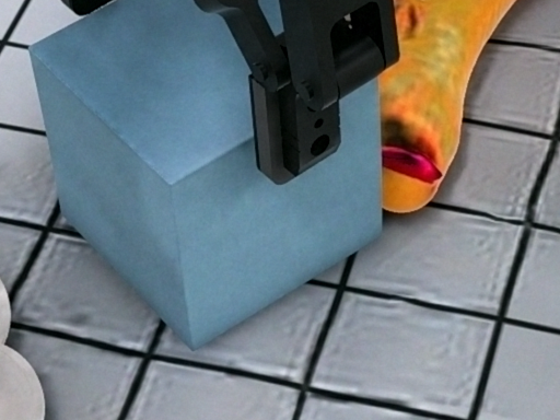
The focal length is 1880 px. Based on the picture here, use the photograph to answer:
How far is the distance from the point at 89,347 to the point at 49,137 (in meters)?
0.064

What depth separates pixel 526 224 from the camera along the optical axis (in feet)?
1.879

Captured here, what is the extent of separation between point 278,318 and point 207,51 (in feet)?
0.272

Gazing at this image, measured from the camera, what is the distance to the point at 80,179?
553 millimetres

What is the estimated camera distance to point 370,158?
544 millimetres

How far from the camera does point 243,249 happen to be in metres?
0.532

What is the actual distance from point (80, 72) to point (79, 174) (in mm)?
39

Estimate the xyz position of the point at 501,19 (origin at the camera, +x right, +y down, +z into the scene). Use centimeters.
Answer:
(7.4, -6.4, 63.6)

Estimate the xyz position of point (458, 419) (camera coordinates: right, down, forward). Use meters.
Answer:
(0.049, 0.058, 0.525)

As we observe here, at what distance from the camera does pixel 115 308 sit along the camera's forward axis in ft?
1.835

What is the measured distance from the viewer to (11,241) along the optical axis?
1.899ft

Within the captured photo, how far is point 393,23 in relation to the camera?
1.470 feet

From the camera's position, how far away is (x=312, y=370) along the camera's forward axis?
1.772ft

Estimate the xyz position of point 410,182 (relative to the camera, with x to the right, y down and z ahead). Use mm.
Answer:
(39, -8, 563)

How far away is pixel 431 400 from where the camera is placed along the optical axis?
1.739 ft

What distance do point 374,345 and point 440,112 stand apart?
7.6 centimetres

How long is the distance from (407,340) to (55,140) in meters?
0.119
